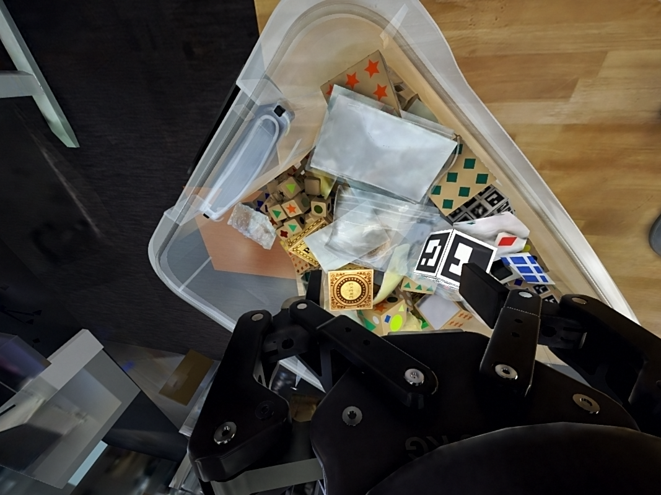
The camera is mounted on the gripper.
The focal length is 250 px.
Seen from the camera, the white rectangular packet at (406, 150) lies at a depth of 225 millimeters.
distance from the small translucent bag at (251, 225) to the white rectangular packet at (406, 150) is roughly 186 millimeters
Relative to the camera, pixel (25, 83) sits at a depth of 1161 millimeters.
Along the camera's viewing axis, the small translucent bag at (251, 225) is 297 millimeters out.
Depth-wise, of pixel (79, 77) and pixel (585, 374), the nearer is pixel (585, 374).
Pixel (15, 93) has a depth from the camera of 1135 millimeters.
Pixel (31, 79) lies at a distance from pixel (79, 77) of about 194 millimeters.
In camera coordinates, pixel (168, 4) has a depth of 967 millimeters.
